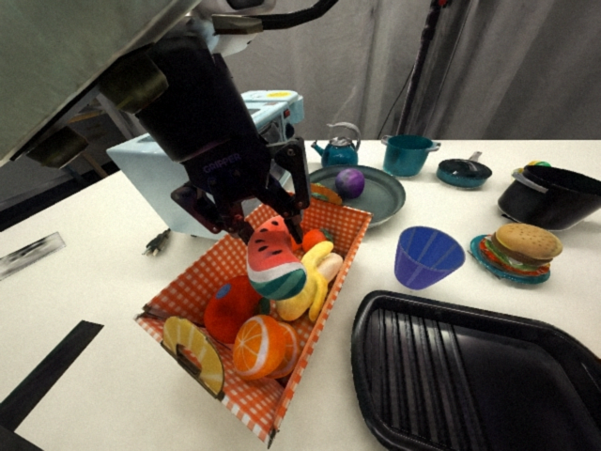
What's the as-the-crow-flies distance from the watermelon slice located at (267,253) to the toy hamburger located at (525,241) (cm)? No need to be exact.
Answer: around 36 cm
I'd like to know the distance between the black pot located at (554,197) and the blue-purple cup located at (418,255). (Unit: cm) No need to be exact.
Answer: around 24 cm
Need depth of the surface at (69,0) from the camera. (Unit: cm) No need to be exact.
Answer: around 4 cm
